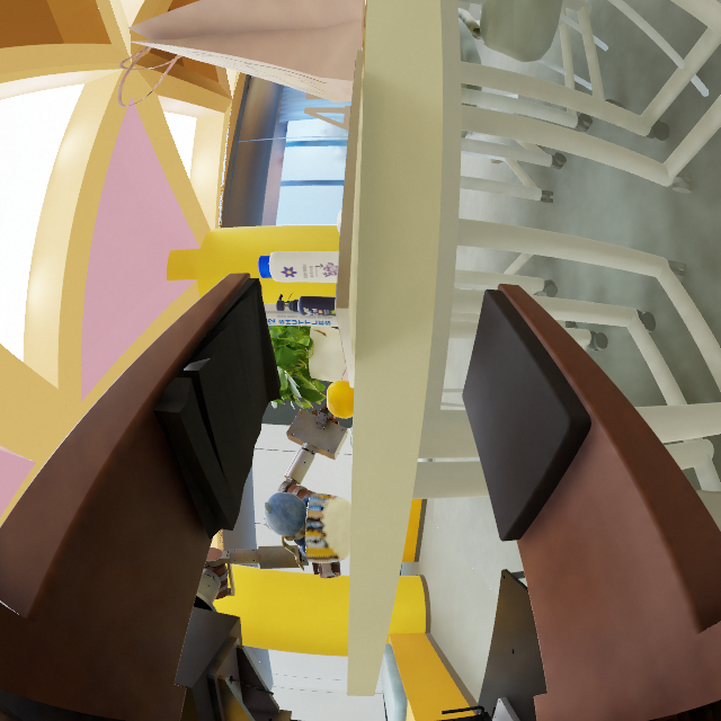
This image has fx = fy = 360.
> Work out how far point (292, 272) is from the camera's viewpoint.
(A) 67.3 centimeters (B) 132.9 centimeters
(A)
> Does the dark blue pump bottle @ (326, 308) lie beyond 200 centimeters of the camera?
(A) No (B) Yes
(A)
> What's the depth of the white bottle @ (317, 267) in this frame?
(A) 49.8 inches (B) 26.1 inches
(B)
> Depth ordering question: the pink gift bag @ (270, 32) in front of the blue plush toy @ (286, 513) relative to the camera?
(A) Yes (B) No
(A)
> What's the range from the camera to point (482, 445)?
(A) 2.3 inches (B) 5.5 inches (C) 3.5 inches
(A)
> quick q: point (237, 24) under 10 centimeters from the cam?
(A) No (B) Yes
(A)
